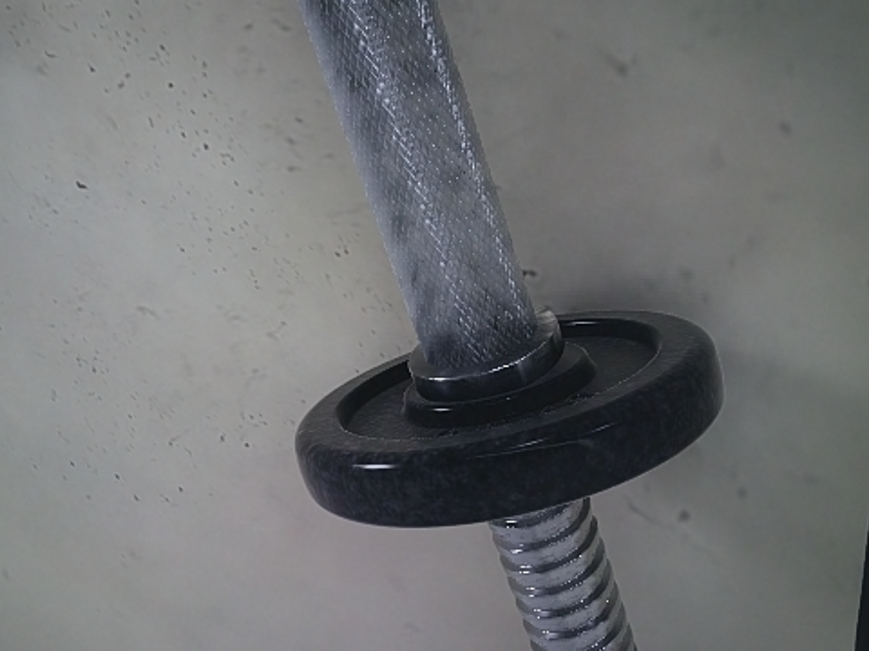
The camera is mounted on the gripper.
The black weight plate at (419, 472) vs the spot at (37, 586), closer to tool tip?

The black weight plate.

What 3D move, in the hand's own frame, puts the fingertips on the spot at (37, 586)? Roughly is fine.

Left: 0.12 m / down: 0.17 m / forward: 0.35 m.

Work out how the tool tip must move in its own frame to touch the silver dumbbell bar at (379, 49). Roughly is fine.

Right: 0.01 m / up: 0.04 m / forward: 0.14 m.

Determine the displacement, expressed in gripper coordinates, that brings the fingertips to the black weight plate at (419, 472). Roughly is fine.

Right: 0.02 m / down: 0.04 m / forward: 0.12 m.

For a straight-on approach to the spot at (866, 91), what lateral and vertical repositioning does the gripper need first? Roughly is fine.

Right: 0.11 m / up: 0.03 m.

